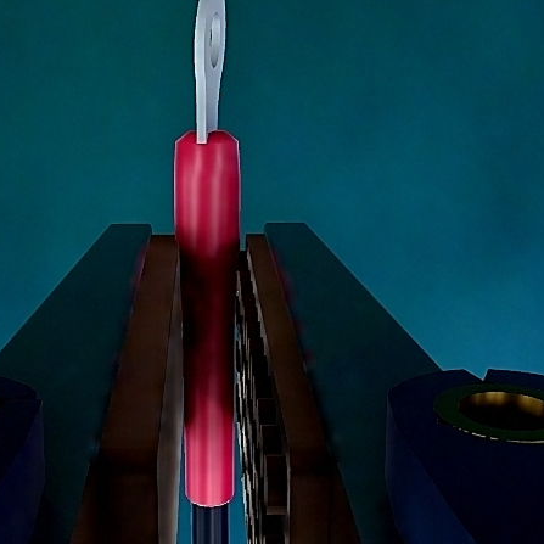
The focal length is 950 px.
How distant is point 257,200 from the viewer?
15.7cm

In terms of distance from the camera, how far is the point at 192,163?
91mm

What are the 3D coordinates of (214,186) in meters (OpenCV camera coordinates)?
(-0.006, -0.008, 0.091)

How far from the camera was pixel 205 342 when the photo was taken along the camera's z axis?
0.10m

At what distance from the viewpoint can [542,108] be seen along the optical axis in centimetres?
15.5

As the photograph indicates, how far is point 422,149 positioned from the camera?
0.512ft

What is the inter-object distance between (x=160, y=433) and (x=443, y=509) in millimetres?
22

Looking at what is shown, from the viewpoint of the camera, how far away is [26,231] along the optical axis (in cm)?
15.6

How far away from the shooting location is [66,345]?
61mm

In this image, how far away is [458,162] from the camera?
6.17 inches

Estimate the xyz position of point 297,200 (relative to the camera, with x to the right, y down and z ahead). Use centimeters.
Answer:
(0.4, -1.2, 15.7)

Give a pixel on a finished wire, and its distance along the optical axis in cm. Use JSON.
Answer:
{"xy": [207, 192], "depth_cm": 9.1}
